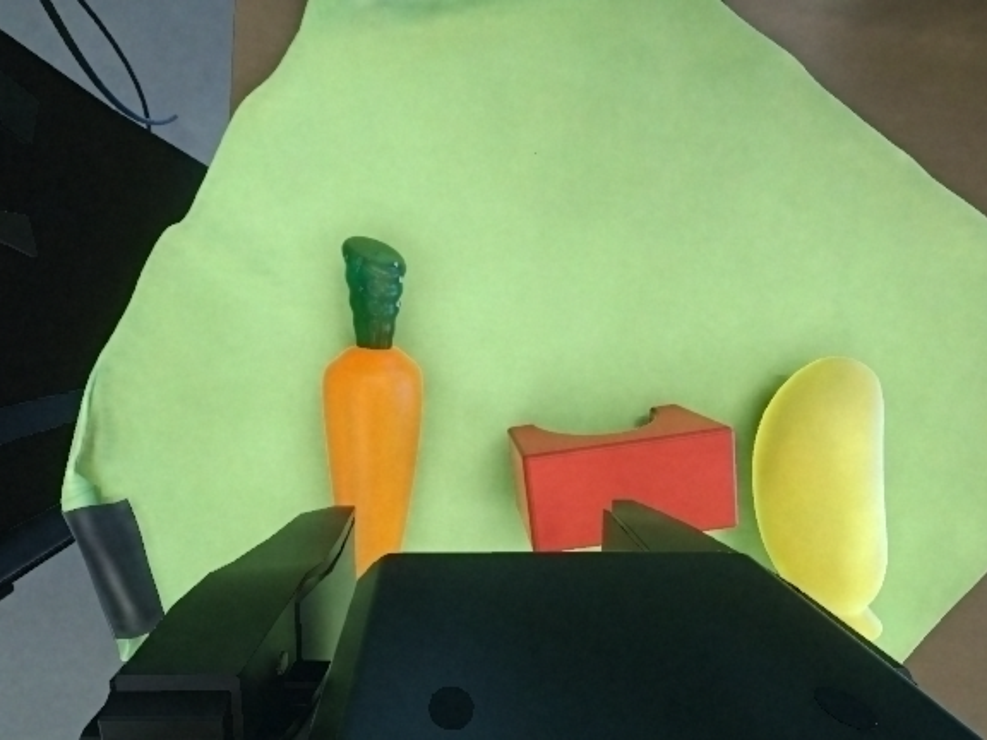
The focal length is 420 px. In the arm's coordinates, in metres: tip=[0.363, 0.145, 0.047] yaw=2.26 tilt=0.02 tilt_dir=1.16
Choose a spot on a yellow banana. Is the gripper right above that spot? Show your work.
Yellow banana: at (816, 429)
Where the gripper would land: (462, 460)
Error right in the picture ≈ 0.101 m
Error up in the picture ≈ 0.018 m
Picture right, in the arm's axes = (cos(yaw), sin(yaw)) = (cos(2.26), sin(2.26)) = (-0.636, 0.772)
Picture up, in the arm's axes = (-sin(yaw), cos(yaw)) = (-0.772, -0.636)
Move = error right × picture right + error up × picture up = 0.101 × (-0.636, 0.772) + 0.018 × (-0.772, -0.636) = (-0.078, 0.067) m
Goal = tip + move = (0.363, 0.145) + (-0.078, 0.067) = (0.285, 0.212) m
Length of the move = √((-0.078)² + 0.067²) = 0.103 m
Lined up (within 0.02 m)? 0.103 ≥ 0.02, so no
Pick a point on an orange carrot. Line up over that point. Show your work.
Orange carrot: at (370, 374)
Where the gripper would land: (462, 460)
Error right in the picture ≈ -0.027 m
Error up in the picture ≈ 0.035 m
Picture right, in the arm's axes = (cos(yaw), sin(yaw)) = (cos(2.26), sin(2.26)) = (-0.636, 0.772)
Picture up, in the arm's axes = (-sin(yaw), cos(yaw)) = (-0.772, -0.636)
Move = error right × picture right + error up × picture up = -0.027 × (-0.636, 0.772) + 0.035 × (-0.772, -0.636) = (-0.010, -0.043) m
Goal = tip + move = (0.363, 0.145) + (-0.010, -0.043) = (0.353, 0.102) m
Length of the move = √((-0.010)² + (-0.043)²) = 0.044 m
Lined up already (within 0.02 m)? 0.044 ≥ 0.02, so no
